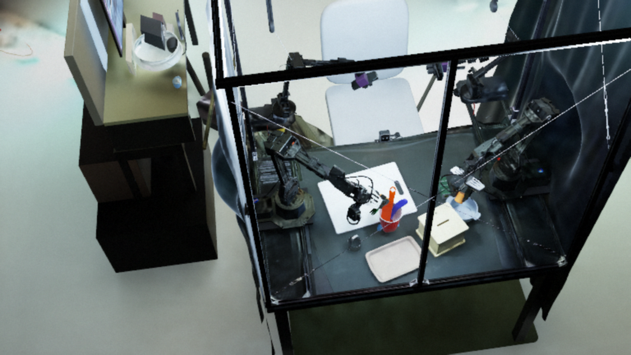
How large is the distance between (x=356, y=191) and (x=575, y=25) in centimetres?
98.6

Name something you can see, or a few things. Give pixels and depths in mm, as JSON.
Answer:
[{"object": "pinkish beige tray", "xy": [399, 252], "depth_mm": 2910}]

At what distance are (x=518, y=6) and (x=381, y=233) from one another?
1.127 meters

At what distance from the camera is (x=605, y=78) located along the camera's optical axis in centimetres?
235.1

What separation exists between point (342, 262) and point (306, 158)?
0.500m

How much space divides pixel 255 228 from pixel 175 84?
3.750ft

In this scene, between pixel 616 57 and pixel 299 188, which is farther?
pixel 299 188

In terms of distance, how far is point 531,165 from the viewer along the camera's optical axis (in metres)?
3.052

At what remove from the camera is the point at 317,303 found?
279.8 centimetres

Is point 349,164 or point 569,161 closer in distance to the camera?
point 569,161

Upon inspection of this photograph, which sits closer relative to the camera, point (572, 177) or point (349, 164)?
point (572, 177)

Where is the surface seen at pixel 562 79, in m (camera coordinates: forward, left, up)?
(2.865, -0.999, 0.397)

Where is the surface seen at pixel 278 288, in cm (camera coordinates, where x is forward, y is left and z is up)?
(284.4, 15.0, -44.4)

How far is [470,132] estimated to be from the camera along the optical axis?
3.266 metres

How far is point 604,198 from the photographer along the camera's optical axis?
2454mm

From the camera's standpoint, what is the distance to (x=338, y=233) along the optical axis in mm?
2972

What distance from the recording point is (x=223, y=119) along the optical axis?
190.4 centimetres

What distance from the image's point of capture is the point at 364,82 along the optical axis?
3.190m
